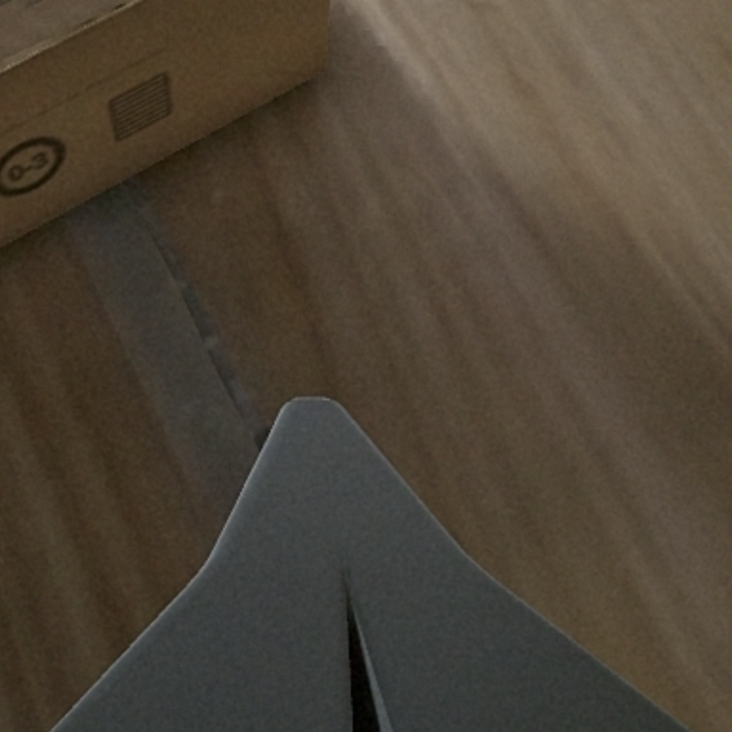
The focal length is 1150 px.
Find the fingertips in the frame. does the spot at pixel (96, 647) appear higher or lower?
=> lower
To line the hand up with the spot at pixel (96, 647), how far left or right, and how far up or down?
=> left 3.8 cm, down 12.5 cm
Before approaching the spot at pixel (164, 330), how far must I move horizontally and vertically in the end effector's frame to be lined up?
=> left 2.6 cm, down 8.8 cm
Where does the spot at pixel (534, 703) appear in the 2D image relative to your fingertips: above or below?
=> below
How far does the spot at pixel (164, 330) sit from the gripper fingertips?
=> about 17.5 cm
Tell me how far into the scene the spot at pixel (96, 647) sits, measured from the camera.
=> about 23.9 cm
